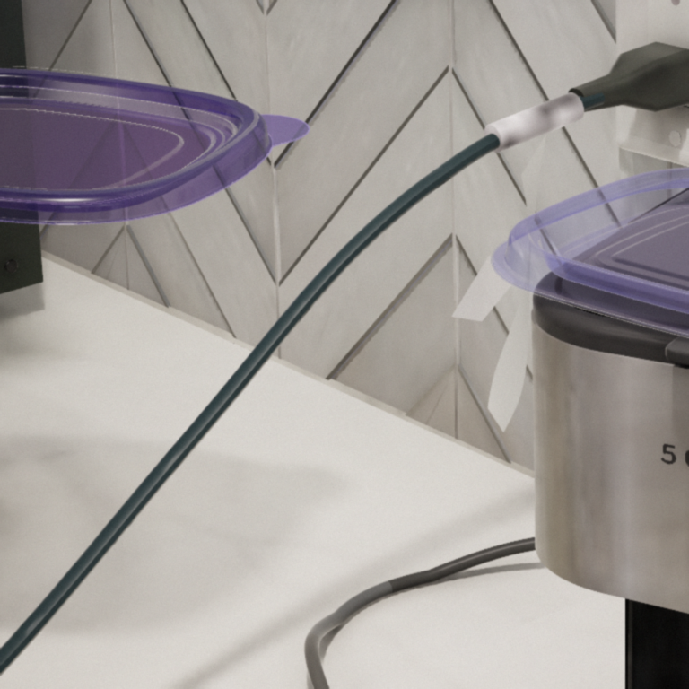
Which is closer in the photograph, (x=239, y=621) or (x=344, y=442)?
(x=239, y=621)

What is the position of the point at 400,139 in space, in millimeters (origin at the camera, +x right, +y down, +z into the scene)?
(27, -100, 1263)

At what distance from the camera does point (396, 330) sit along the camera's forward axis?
4.288 ft

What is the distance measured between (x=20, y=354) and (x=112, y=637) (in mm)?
351

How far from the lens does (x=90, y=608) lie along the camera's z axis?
1.123m

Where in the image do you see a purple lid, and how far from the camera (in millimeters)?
(74, 150), 1010 millimeters

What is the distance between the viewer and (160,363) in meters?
1.397

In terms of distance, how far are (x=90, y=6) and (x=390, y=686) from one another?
21.90 inches

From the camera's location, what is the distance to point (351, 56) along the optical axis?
4.196ft

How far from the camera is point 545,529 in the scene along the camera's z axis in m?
0.747

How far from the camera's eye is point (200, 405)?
4.391ft

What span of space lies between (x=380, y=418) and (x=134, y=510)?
0.378 metres

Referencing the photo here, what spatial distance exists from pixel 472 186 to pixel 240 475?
0.179 m

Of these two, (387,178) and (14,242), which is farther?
(14,242)

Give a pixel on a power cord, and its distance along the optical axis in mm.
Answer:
[645,75], 1057 mm

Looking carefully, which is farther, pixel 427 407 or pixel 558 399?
pixel 427 407

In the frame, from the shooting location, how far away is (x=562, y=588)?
3.691ft

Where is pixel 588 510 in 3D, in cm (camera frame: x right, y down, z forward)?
(6.8, 4.7, 72.7)

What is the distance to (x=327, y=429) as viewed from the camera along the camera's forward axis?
130.3 centimetres
